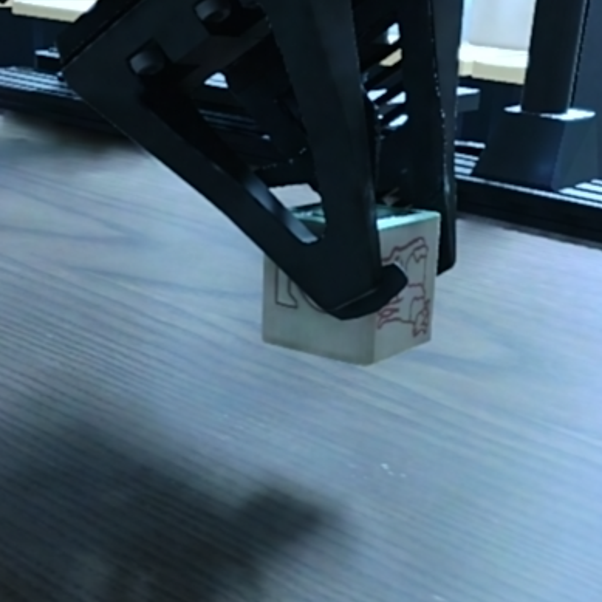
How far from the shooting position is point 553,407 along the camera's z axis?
0.309 metres

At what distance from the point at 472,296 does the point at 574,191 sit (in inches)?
5.66

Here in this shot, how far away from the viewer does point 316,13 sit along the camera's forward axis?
19.9cm

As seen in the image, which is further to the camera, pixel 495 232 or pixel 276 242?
pixel 495 232

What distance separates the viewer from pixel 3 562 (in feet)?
0.700

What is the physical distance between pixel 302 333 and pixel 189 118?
0.054 m

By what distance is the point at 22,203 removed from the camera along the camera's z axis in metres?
0.499

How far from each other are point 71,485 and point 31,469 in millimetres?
13

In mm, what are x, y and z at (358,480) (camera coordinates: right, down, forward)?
(14, 45, 258)

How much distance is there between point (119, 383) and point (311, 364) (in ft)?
0.201

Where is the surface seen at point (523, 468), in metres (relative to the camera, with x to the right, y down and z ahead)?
(0.058, 0.043, 0.270)

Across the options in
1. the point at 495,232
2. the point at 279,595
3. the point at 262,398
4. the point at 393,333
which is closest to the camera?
the point at 279,595

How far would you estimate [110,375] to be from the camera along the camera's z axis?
0.310 metres

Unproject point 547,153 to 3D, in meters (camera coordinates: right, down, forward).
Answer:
(0.123, -0.073, 0.523)

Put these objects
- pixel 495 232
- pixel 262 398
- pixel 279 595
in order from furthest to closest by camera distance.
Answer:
1. pixel 495 232
2. pixel 262 398
3. pixel 279 595

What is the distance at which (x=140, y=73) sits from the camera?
0.730ft

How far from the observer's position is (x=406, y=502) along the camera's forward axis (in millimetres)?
249

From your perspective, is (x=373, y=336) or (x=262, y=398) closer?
(x=373, y=336)

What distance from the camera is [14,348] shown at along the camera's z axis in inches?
12.77

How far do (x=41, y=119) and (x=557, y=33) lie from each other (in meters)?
0.369

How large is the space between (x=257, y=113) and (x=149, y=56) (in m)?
0.053

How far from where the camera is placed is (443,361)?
1.112 ft
